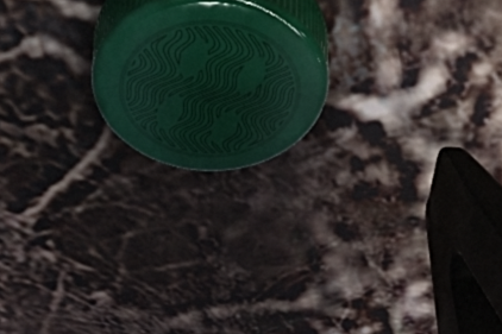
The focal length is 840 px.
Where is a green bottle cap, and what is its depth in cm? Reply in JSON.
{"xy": [175, 52], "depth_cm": 13.2}
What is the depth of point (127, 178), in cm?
17.0
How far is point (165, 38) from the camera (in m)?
0.130
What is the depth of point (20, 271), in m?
0.192
